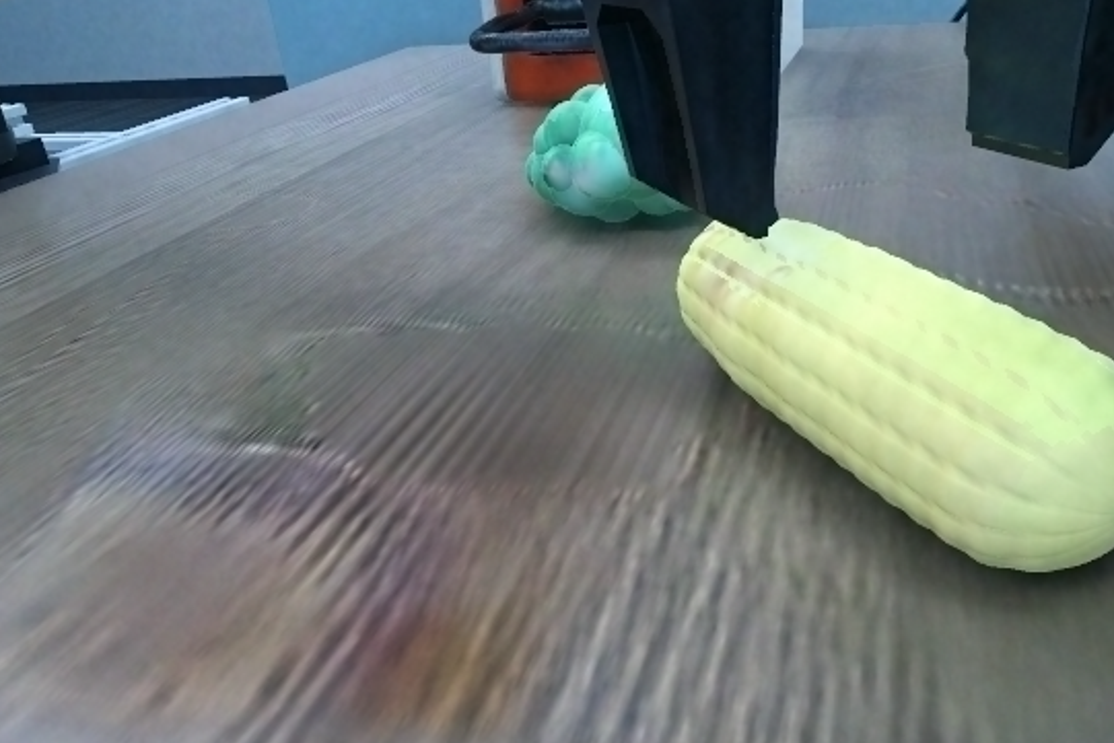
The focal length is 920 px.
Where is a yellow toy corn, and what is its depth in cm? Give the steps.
Location: (799, 307)
Opposite edges: (861, 481), (967, 290)
Size in the image = √((967 - 861)² + (481 - 290)²) = 218 px
Actual size ≈ 3.2 cm
Distance = focal length · actual size / size in the image = 920 · 3.2 / 218 = 13.5 cm
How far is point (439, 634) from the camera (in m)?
0.126
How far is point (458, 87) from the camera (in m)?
0.513
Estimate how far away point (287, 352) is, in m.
0.213
